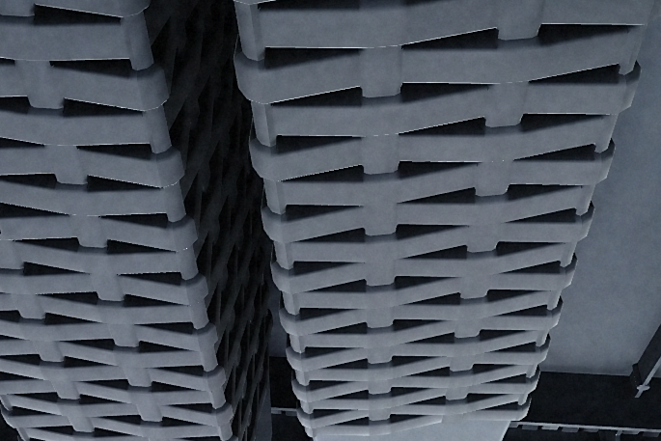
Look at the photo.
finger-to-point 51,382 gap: 13.8 cm
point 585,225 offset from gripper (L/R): 4.5 cm to the right
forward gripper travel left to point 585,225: 4.3 cm
